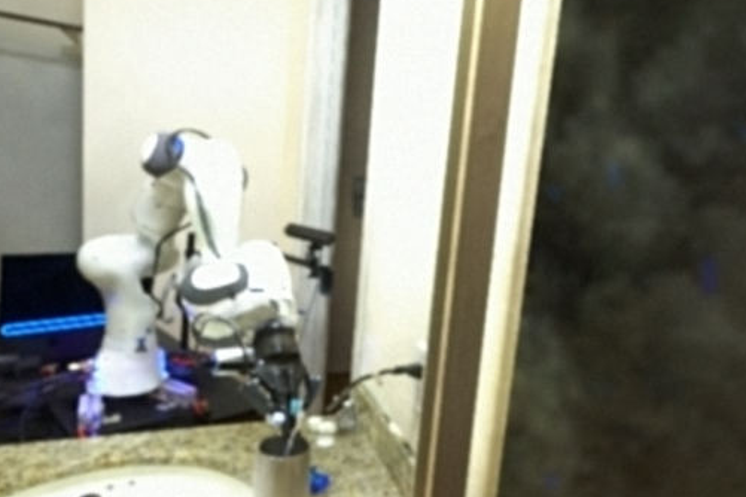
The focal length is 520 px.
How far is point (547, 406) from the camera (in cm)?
87.8
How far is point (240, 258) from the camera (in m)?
0.902
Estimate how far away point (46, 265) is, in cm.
147.8
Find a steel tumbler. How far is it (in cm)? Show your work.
Pixel: (285, 491)
Endpoints: (253, 476), (311, 481)
Size in pixels = √((311 - 253)² + (481 - 476)²) = 58 px
Real size ≈ 8.5 cm
Depth = focal length × real size / size in pixels = 520 × 8.5 / 58 = 76.2 cm
